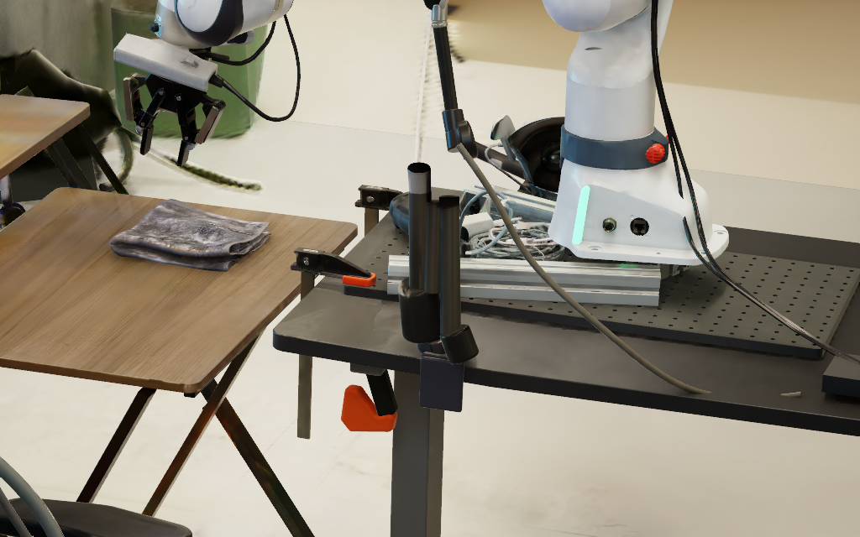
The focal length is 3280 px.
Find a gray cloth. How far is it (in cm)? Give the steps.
Pixel: (165, 241)
Opposite edges: (135, 225), (260, 247)
Apparent size = sqrt((260 - 135)^2 + (247 - 225)^2) = 127 px
Real size ≈ 17.3 cm
Distance from the camera = focal length * real size / apparent size = 3280 * 17.3 / 127 = 446.8 cm
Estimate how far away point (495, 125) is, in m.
4.241
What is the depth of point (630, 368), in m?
3.866
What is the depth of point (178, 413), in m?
5.693
